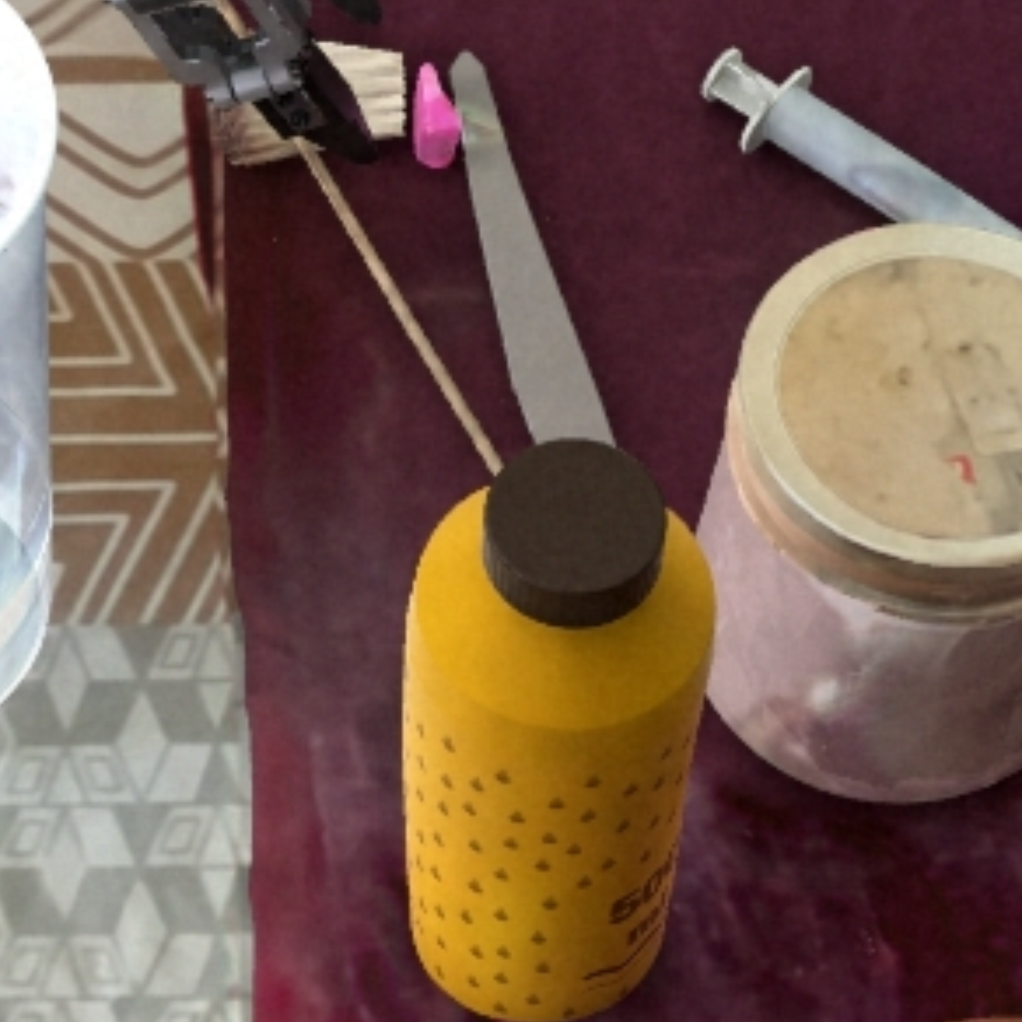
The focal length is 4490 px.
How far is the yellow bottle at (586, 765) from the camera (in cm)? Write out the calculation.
Physical span ≈ 6.6 cm
Endpoints: (402, 741), (689, 779)
Apparent span = √((689 − 402)² + (779 − 741)²) = 290 px
Depth = focal length × physical span ÷ apparent span = 4490 × 6.6 ÷ 290 = 102.2 cm
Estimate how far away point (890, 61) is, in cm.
126.3
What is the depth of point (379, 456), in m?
1.20
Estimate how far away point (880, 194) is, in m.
1.22
